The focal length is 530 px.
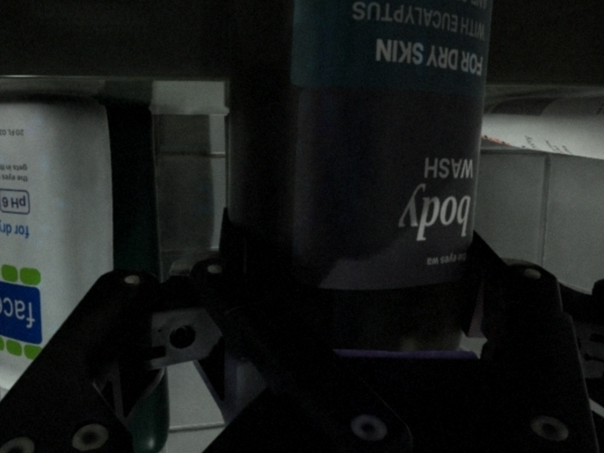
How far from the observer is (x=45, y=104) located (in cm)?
21.1

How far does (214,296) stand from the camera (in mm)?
109

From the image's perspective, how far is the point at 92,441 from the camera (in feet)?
0.239

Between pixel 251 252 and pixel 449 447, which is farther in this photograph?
pixel 251 252

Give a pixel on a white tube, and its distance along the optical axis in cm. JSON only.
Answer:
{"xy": [582, 132], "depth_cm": 24.0}

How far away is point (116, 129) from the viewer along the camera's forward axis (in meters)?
0.292

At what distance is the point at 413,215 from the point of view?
12.9 centimetres

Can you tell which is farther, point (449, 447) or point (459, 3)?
point (459, 3)

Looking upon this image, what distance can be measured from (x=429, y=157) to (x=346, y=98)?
25 millimetres

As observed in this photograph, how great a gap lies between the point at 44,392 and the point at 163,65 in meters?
0.134

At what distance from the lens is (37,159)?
212mm

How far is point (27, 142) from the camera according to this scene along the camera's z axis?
0.693 ft

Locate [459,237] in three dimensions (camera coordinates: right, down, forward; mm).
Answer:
(40, 3, 140)

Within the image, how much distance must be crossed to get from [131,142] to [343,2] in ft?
0.689

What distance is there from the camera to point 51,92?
0.720 feet

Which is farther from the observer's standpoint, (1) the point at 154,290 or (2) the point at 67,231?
(2) the point at 67,231

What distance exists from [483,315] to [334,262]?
44 millimetres

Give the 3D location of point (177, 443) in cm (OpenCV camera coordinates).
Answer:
(-10.3, 17.8, 42.5)
